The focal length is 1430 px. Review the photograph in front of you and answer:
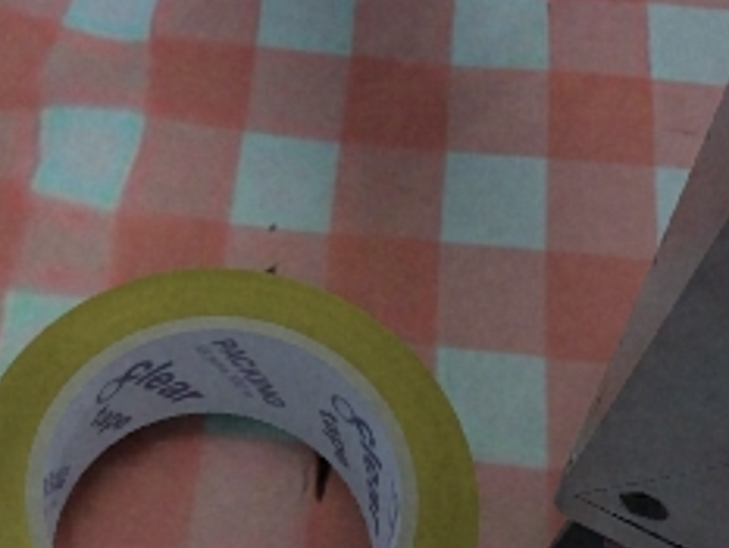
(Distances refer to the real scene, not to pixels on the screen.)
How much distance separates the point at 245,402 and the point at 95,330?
50 millimetres

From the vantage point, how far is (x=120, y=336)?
317 mm

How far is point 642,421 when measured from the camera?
148mm

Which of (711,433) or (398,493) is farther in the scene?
(398,493)

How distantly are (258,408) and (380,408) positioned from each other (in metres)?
0.047

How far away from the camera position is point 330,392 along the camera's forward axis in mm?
329

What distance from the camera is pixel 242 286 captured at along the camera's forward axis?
328 millimetres

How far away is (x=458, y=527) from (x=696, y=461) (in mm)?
159

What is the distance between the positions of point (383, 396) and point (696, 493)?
0.167 m

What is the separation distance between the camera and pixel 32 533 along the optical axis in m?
0.289

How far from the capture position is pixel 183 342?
324mm

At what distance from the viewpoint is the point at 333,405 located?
332 mm

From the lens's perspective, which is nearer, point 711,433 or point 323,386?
point 711,433

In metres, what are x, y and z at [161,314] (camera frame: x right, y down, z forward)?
(-0.046, 0.009, 0.321)

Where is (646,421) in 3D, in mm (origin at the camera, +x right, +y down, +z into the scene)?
(28, 15, 147)

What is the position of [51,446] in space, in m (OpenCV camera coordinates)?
(-0.068, 0.037, 0.304)

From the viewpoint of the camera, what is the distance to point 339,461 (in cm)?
34.9

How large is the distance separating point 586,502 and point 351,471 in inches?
7.21

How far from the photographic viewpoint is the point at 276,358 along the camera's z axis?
32.9 centimetres
